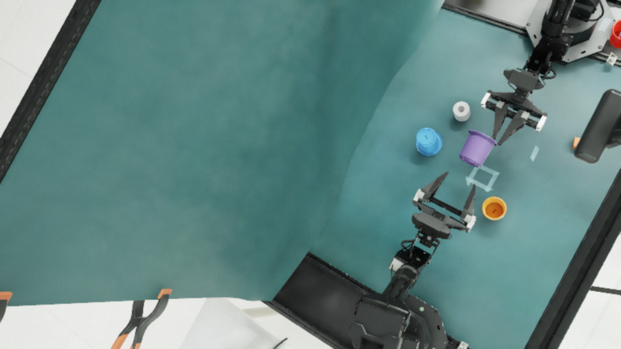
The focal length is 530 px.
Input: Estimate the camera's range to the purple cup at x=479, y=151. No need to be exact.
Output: 1.3 m
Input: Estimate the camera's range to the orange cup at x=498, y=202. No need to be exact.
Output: 1.4 m
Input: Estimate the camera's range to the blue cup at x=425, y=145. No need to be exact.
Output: 1.4 m
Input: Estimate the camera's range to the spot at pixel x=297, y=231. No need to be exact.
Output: 1.5 m
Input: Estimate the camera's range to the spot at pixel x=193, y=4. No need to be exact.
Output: 0.8 m
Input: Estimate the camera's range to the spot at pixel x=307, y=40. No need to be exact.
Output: 1.1 m
